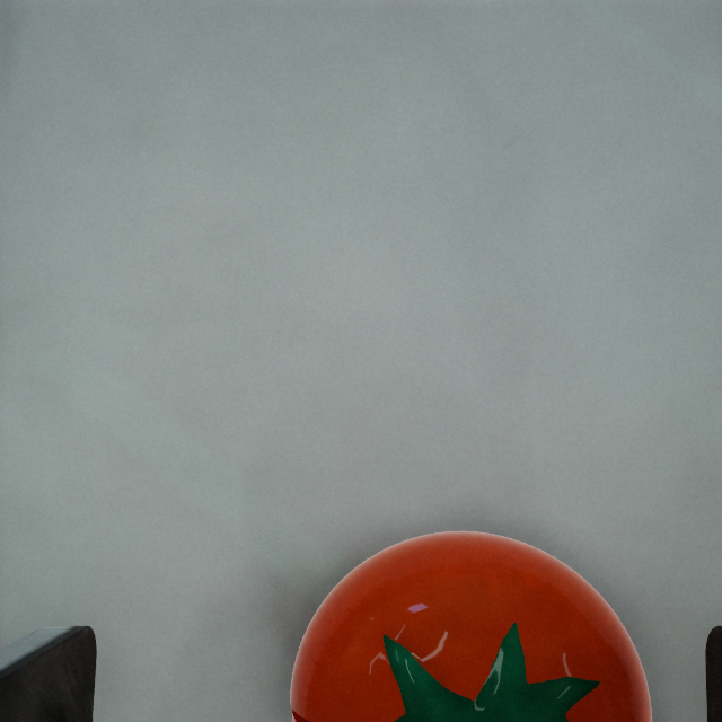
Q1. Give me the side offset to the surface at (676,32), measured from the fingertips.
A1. Right 6 cm

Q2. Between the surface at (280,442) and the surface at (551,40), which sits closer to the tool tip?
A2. The surface at (280,442)

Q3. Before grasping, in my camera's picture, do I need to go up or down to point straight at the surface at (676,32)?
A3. Up

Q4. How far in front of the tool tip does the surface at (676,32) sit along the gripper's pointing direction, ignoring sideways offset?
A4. 4 cm

